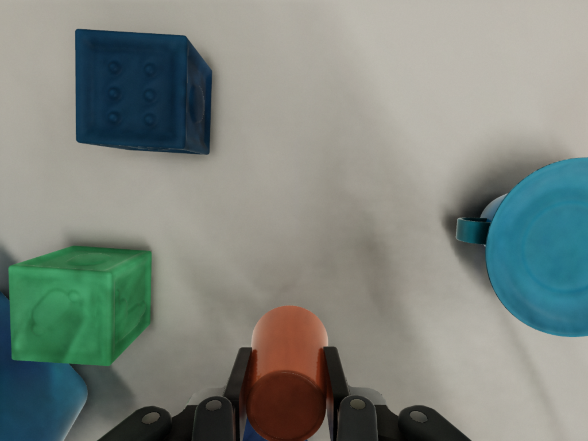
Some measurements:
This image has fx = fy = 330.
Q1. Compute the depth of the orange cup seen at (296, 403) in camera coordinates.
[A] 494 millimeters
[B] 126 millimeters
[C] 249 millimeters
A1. B

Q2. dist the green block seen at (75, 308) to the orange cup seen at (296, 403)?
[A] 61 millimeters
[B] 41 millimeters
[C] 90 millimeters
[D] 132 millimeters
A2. D

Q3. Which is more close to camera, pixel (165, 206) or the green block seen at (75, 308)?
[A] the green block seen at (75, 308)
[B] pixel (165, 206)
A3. A

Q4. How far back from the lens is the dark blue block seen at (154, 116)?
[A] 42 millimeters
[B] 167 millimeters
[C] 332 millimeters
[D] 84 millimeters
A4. B

